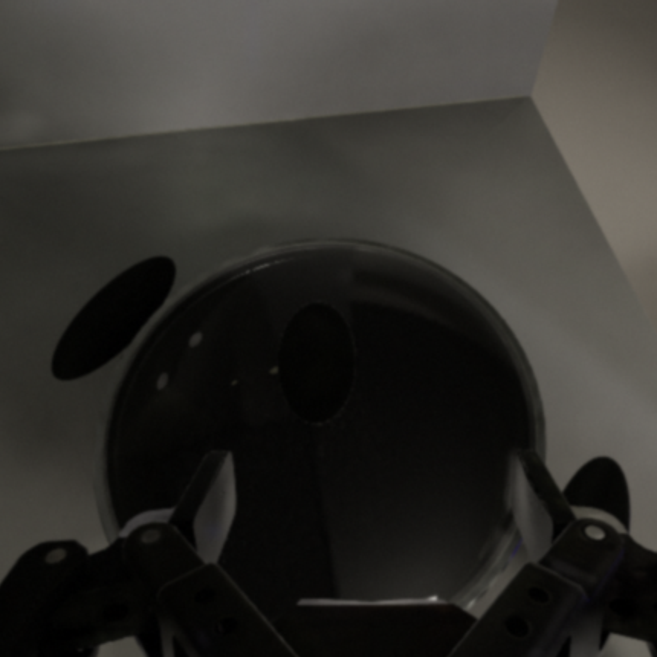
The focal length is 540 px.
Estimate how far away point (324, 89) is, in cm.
56.7
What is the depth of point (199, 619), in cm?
9.4
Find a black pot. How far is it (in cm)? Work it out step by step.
Location: (97, 324)
Edges: (59, 380), (165, 256)
Size in pixels = sqrt((165 - 59)^2 + (380 - 256)^2) = 163 px
Physical size: about 9.7 cm
Depth = focal length * physical size / size in pixels = 540 * 9.7 / 163 = 32.1 cm
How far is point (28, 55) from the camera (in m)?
0.490
